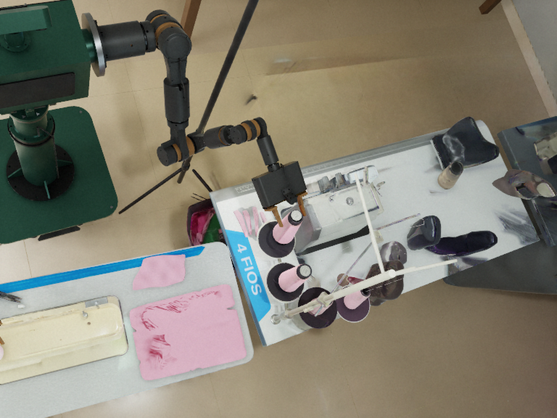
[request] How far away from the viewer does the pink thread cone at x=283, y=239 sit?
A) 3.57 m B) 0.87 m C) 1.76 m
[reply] C
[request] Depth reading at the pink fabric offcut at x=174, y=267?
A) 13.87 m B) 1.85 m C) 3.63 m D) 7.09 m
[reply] B
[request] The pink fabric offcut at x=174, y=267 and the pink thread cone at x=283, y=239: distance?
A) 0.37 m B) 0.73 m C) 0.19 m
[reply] A
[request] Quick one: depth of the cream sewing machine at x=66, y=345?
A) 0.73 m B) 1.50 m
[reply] B
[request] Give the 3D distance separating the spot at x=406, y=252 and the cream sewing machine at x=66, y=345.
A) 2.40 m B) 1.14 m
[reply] B
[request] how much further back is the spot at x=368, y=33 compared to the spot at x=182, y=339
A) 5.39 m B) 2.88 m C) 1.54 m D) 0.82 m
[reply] C
